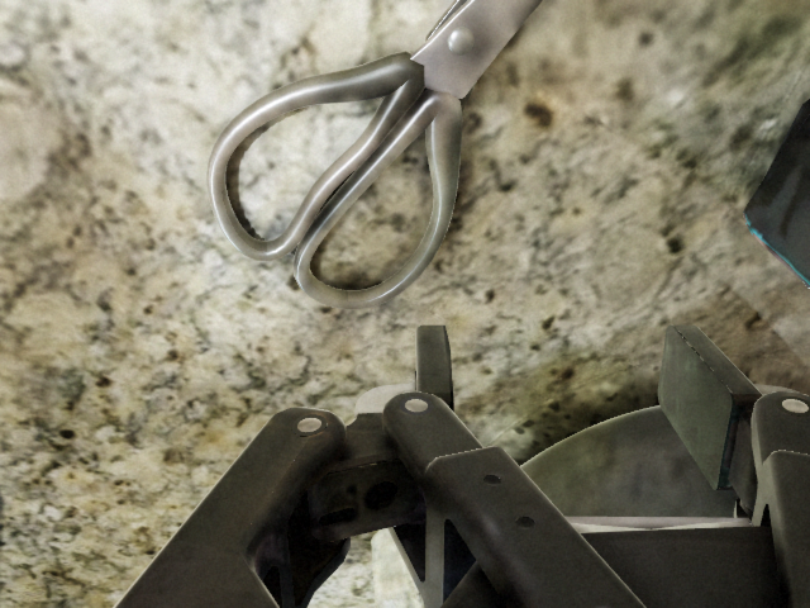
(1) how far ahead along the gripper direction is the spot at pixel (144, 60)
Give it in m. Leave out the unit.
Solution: 0.079
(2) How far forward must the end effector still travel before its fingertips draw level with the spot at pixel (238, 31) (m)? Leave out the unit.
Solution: 0.081
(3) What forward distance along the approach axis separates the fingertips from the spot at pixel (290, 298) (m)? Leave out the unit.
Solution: 0.107
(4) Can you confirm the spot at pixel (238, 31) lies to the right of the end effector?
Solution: no
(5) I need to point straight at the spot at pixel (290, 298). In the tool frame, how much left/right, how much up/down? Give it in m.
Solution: left: 0.086, down: 0.027
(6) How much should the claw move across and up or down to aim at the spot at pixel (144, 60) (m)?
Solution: left: 0.122, up: 0.067
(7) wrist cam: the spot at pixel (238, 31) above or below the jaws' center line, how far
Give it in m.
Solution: up: 0.075
